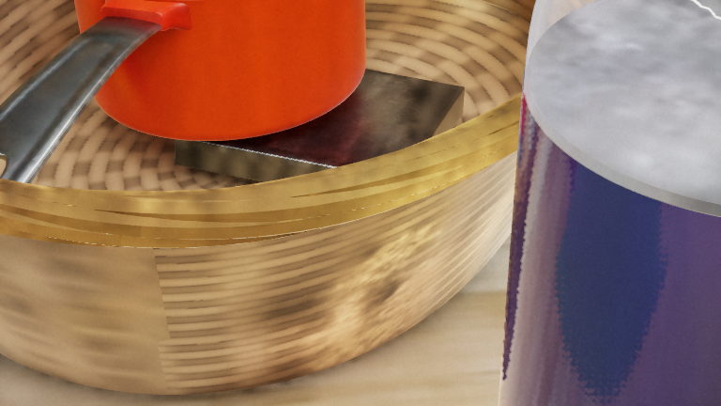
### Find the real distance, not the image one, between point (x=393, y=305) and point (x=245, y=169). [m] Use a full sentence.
The distance of point (x=393, y=305) from point (x=245, y=169) is about 0.060m.

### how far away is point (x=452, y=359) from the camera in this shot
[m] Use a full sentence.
From the viewpoint of this photo, point (x=452, y=359) is 0.389m away.

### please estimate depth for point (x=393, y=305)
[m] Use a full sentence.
The distance between the lens and point (x=393, y=305) is 0.378m.

